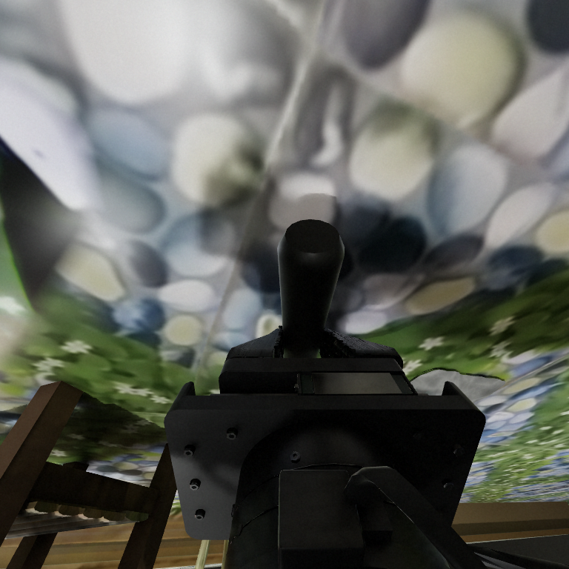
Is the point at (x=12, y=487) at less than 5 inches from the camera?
no
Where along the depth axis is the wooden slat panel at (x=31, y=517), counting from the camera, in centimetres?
~24.9 centimetres
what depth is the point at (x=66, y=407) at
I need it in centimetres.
~27.6 centimetres
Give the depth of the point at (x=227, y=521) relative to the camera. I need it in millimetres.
~92 millimetres
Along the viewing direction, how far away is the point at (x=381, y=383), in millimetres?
~85 millimetres
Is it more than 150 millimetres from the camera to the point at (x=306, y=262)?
no
